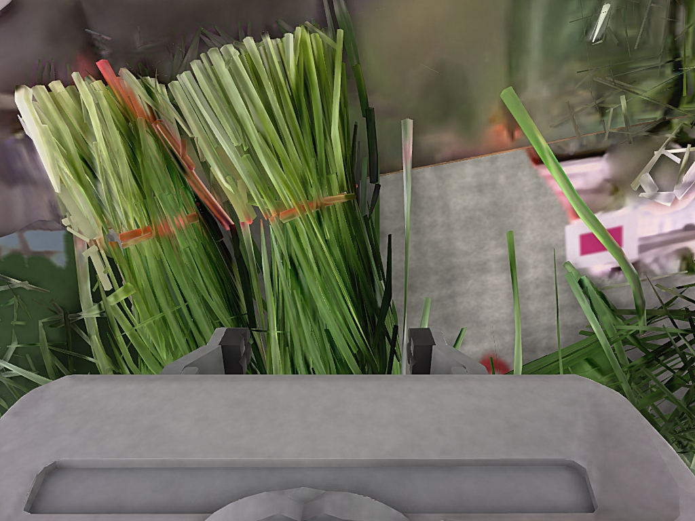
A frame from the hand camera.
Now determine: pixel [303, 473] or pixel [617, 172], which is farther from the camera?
pixel [617, 172]
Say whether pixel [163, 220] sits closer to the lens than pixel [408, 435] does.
No.
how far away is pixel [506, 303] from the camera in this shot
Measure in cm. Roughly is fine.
33
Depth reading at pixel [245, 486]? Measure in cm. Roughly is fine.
11
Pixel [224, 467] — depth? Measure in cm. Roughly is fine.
11
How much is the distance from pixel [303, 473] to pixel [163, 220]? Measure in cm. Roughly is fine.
22
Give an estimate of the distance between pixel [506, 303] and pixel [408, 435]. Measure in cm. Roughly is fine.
24
